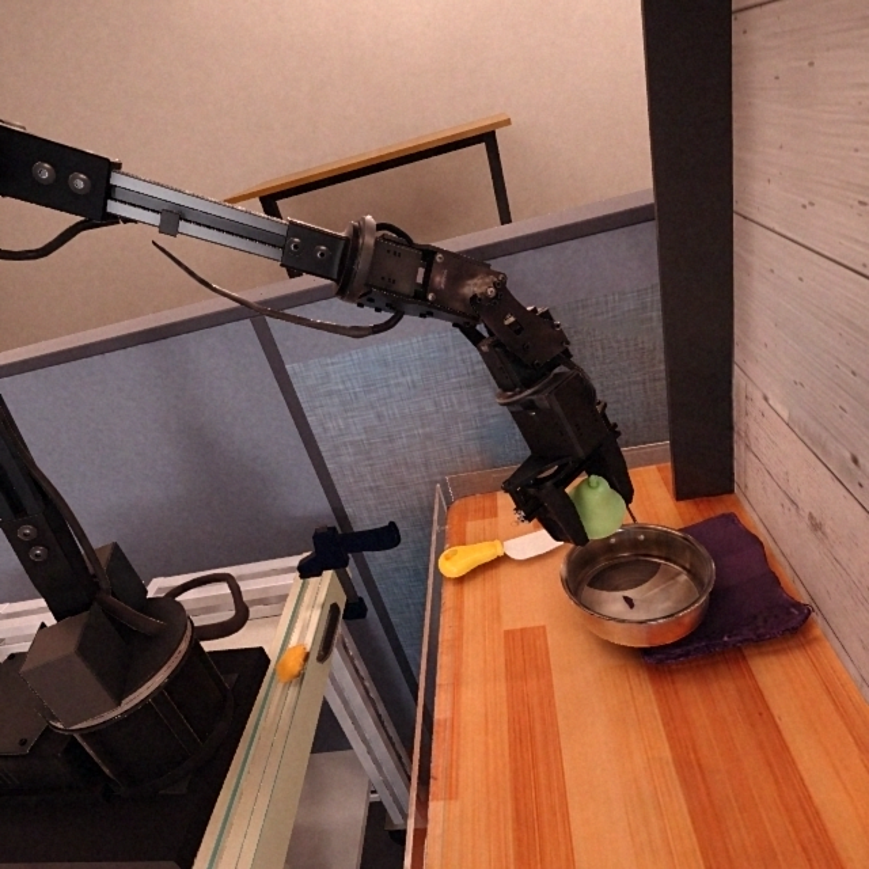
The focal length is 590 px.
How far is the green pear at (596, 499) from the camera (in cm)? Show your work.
Physical size ≈ 4.2 cm
Edge pixels: (586, 476), (612, 533)
Size in pixels = √((612 - 586)² + (533 - 476)²) = 63 px
Depth = focal length · physical size / size in pixels = 590 · 4.2 / 63 = 39.3 cm
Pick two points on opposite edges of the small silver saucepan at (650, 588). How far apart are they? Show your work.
Physical size ≈ 9.7 cm
Edge pixels: (569, 551), (705, 614)
Size in pixels = √((705 - 569)² + (614 - 551)²) = 150 px
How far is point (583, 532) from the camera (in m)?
0.379
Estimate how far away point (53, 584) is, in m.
0.338
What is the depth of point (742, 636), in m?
0.364
